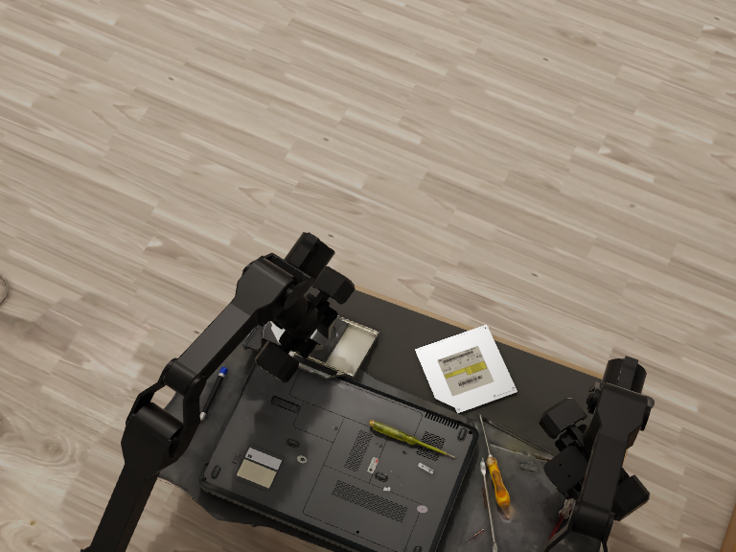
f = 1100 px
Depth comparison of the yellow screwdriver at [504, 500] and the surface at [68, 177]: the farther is the surface at [68, 177].
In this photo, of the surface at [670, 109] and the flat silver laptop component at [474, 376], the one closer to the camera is the flat silver laptop component at [474, 376].
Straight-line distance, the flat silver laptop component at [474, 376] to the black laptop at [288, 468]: 34 cm.
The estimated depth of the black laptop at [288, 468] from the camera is 170 cm.
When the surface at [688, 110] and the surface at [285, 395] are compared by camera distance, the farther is the surface at [688, 110].
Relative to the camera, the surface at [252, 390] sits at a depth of 176 cm.
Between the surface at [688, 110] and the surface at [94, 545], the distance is 158 cm.
